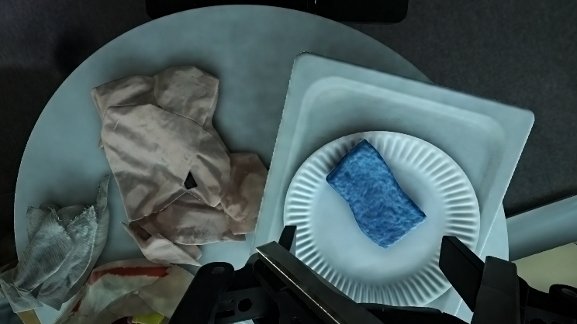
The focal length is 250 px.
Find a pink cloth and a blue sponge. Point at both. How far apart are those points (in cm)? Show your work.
Pink cloth: pixel (162, 174), depth ≈ 44.5 cm
Blue sponge: pixel (371, 175), depth ≈ 26.8 cm
Difference across the image ≈ 34.0 cm
Depth difference = 44.5 - 26.8 = 17.7 cm
Straight-line distance = sqrt(difference across the image^2 + depth difference^2) = sqrt(34.0^2 + 17.7^2) = 38.3 cm
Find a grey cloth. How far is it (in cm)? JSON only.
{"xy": [55, 280], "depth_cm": 46.9}
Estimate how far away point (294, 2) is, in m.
0.52
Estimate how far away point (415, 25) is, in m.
1.08
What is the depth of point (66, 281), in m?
0.47
